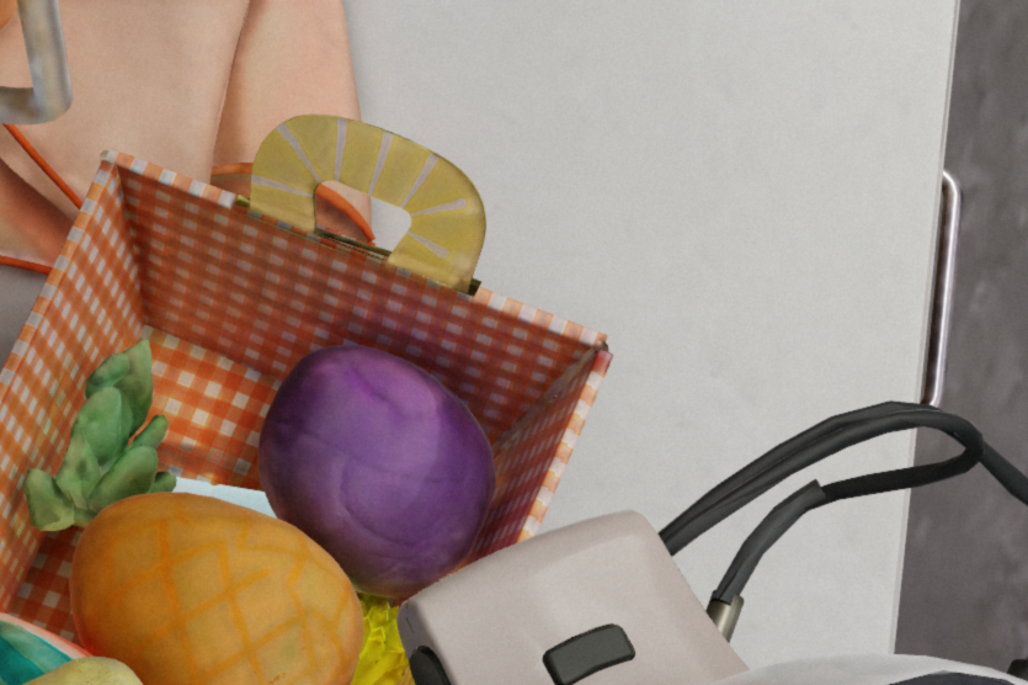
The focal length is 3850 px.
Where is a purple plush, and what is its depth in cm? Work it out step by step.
Position in the image: (365, 486)
Edge pixels: (284, 379), (468, 552)
Apparent span = √((468 − 284)² + (552 − 379)²) = 253 px
Actual span ≈ 8.5 cm
Distance = focal length × actual span / apparent span = 3850 × 8.5 / 253 = 129.3 cm
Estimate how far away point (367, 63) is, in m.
1.393
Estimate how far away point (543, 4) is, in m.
1.401
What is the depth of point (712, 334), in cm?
136.9
